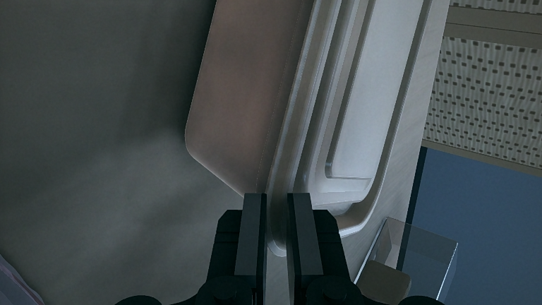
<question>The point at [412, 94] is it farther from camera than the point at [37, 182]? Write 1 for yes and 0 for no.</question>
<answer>1</answer>
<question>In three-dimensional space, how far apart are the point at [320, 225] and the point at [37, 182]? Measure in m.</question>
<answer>0.087 m.</answer>
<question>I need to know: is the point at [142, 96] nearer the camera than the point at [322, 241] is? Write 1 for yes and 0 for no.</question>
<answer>0</answer>
